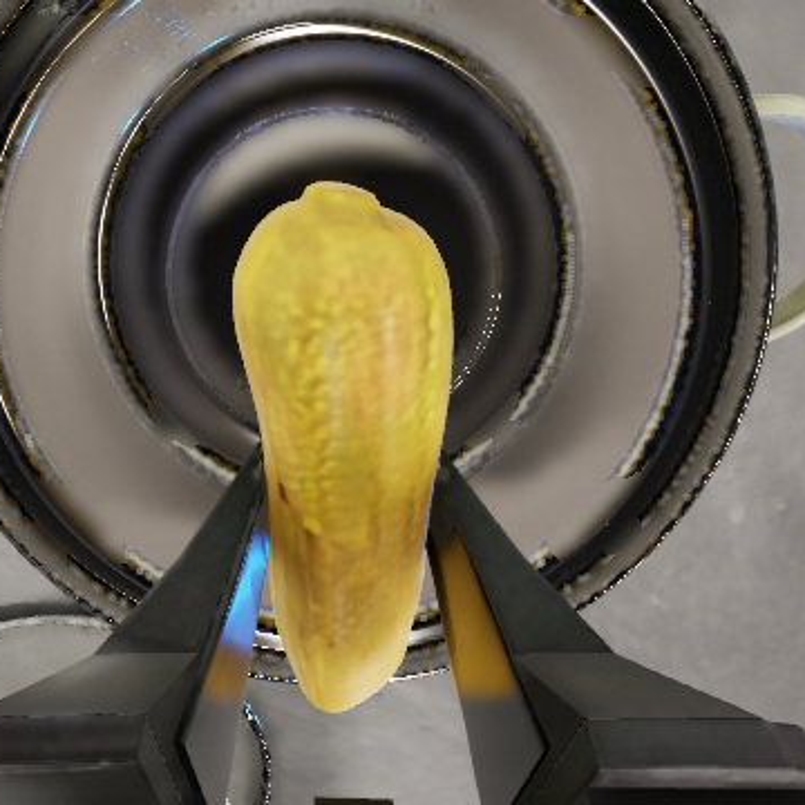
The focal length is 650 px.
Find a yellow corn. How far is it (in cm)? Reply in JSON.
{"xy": [347, 278], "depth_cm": 10.1}
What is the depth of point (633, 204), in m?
0.20
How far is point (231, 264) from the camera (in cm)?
25.5
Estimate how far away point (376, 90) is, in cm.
23.6
